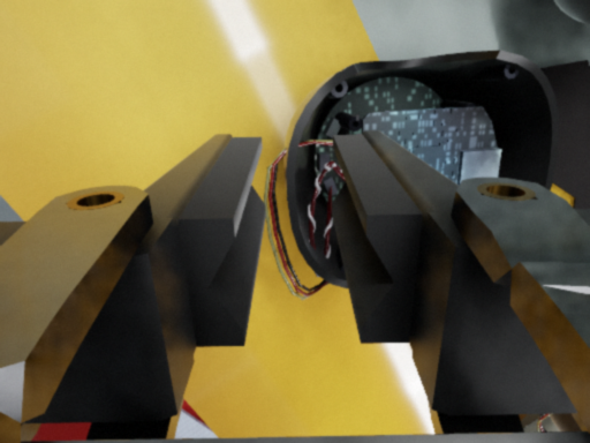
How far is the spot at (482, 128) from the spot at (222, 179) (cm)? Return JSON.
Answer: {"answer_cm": 10.5}
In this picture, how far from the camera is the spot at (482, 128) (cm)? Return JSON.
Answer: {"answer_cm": 14.0}
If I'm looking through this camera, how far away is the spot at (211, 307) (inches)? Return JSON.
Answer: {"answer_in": 2.4}
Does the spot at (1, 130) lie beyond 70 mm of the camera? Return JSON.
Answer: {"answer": true}
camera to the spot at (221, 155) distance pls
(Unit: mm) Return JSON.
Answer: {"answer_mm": 88}
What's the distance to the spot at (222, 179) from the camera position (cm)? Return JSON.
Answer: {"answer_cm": 7.2}
